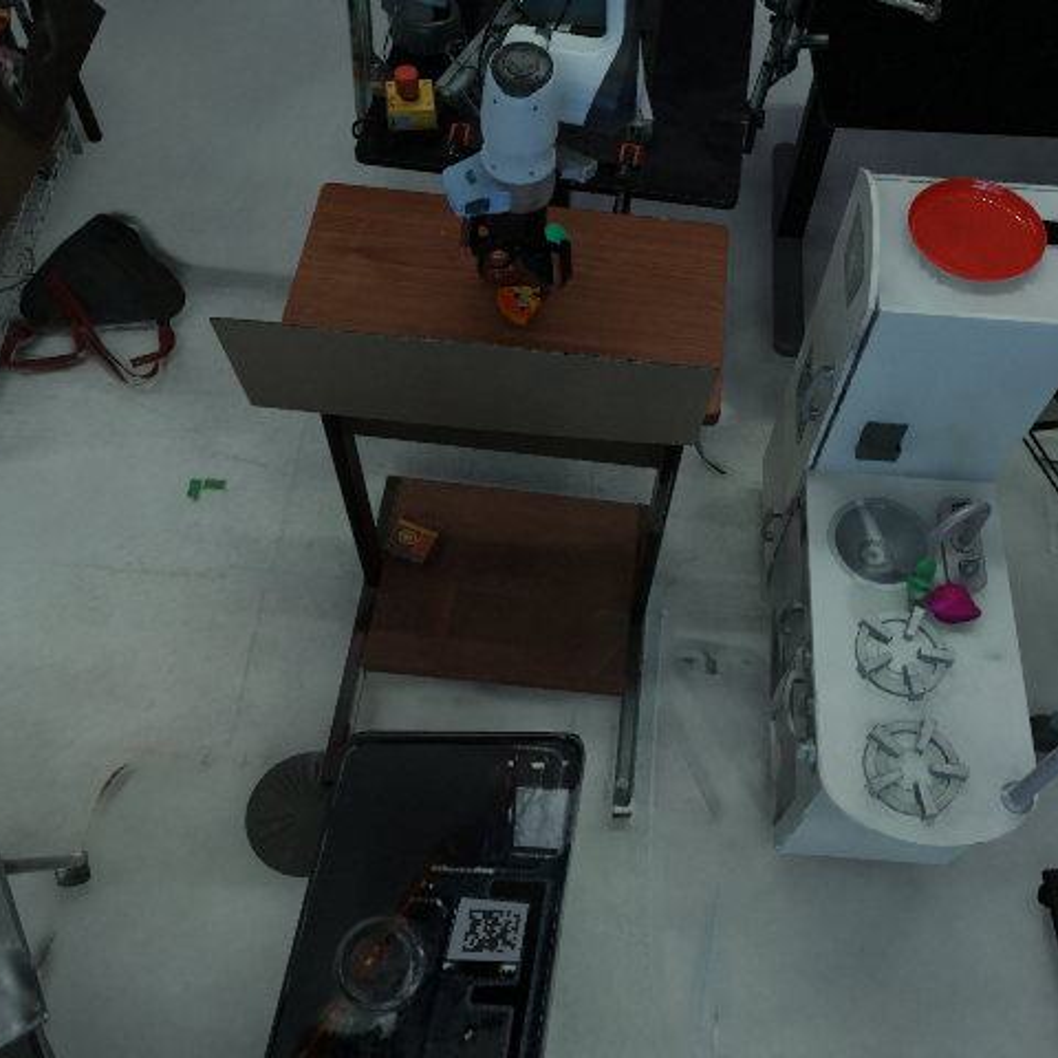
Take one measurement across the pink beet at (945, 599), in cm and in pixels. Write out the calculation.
Actual span ≈ 10.1 cm
Opposite edges: (917, 574), (970, 621)
Span in pixels = √((970 − 917)² + (621 − 574)²) = 71 px
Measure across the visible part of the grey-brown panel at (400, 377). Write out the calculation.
Actual span ≈ 59.7 cm
Opposite edges: (229, 361), (707, 408)
Span in pixels = √((707 − 229)² + (408 − 361)²) = 480 px
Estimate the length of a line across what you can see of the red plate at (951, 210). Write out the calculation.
Actual span ≈ 17.7 cm
Opposite edges: (910, 230), (1044, 230)
Span in pixels = 1044 − 910 = 134 px
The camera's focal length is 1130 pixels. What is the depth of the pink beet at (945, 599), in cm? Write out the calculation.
Distance from the camera = focal length × actual span / span in pixels = 1130 × 10.1 / 71 = 160.7 cm
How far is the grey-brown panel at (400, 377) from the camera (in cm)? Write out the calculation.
Distance from the camera = focal length × actual span / span in pixels = 1130 × 59.7 / 480 = 140.5 cm
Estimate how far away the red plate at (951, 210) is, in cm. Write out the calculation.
Distance from the camera = focal length × actual span / span in pixels = 1130 × 17.7 / 134 = 149.3 cm
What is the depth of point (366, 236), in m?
1.596
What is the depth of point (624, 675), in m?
2.021
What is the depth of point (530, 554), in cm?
213.7
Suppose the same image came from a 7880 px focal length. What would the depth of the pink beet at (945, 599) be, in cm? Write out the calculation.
Distance from the camera = focal length × actual span / span in pixels = 7880 × 10.1 / 71 = 1121.0 cm
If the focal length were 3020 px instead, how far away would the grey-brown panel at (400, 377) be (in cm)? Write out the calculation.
Distance from the camera = focal length × actual span / span in pixels = 3020 × 59.7 / 480 = 375.6 cm
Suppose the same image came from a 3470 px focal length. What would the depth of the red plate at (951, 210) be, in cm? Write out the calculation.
Distance from the camera = focal length × actual span / span in pixels = 3470 × 17.7 / 134 = 458.4 cm
